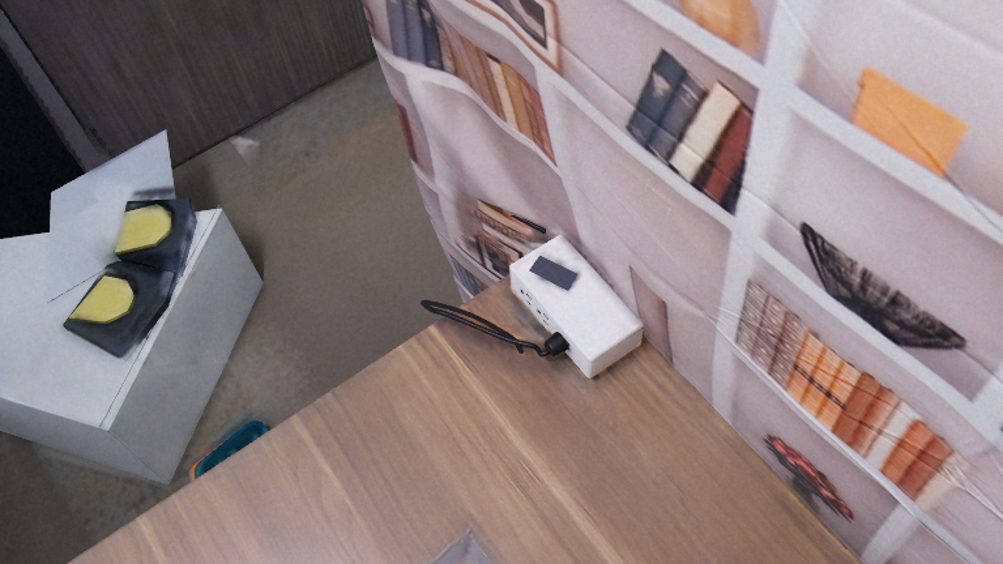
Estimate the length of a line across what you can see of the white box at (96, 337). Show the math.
Actual size ≈ 57.8 cm
Endpoints: (46, 445), (172, 175)
Size in pixels = √((172 - 46)² + (445 - 175)²) = 298 px
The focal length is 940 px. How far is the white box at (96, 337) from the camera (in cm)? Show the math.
Depth = focal length · actual size / size in pixels = 940 · 57.8 / 298 = 182.3 cm
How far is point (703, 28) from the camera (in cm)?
53.7
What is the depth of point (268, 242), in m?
2.140
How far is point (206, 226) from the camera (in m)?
1.816
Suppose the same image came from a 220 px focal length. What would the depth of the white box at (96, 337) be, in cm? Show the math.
Depth = focal length · actual size / size in pixels = 220 · 57.8 / 298 = 42.7 cm
